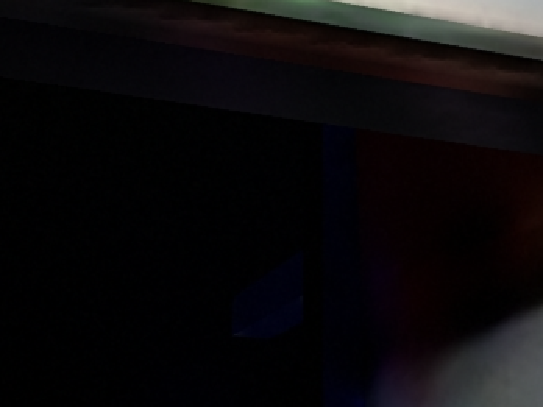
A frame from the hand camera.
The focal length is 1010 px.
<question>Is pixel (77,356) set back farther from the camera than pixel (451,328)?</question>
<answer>Yes</answer>
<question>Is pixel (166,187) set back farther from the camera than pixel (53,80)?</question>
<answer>Yes</answer>
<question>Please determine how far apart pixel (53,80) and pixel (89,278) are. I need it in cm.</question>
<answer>71.0</answer>
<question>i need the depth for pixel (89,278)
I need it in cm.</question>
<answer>101.7</answer>
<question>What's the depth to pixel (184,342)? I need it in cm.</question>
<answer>103.3</answer>
